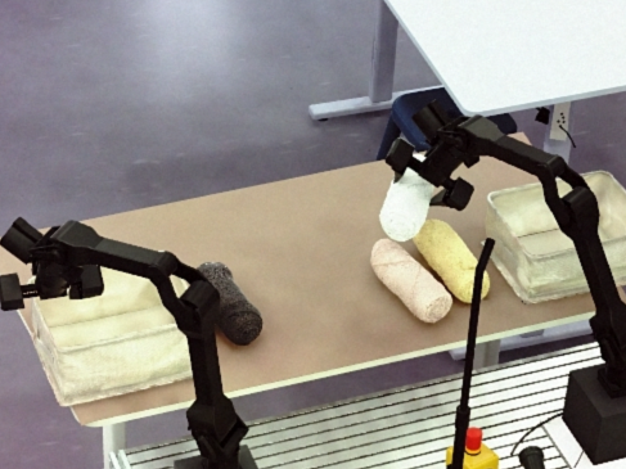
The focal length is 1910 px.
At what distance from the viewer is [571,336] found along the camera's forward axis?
202.82 inches

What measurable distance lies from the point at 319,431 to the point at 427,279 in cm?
36.8

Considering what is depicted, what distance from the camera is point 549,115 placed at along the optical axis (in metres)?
4.695

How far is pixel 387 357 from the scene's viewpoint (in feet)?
12.242

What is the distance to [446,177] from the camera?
3737 millimetres

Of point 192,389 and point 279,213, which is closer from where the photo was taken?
point 192,389

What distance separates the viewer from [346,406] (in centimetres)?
381.9

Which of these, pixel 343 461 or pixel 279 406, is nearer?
pixel 343 461

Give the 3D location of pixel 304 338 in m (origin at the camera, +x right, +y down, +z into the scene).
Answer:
(-0.018, 0.205, 3.759)

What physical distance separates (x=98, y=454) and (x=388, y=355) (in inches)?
49.89

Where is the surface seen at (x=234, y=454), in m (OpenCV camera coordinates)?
(-0.139, 0.388, 3.383)

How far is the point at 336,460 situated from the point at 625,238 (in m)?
0.745

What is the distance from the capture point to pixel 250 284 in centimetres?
388.4

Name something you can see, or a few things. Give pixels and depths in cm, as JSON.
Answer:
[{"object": "pink rolled towel", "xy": [395, 271], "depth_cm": 384.3}]

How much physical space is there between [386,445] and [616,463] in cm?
44.8

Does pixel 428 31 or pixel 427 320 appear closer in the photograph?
pixel 427 320

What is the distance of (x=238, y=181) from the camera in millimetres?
5687

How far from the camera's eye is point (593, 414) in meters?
3.652
